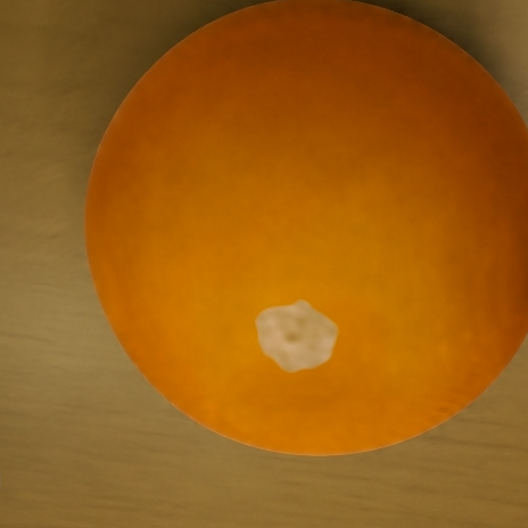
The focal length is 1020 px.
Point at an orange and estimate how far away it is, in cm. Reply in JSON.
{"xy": [381, 196], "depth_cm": 13.6}
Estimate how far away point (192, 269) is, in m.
0.14
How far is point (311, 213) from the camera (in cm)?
13.6
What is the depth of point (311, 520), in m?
0.25
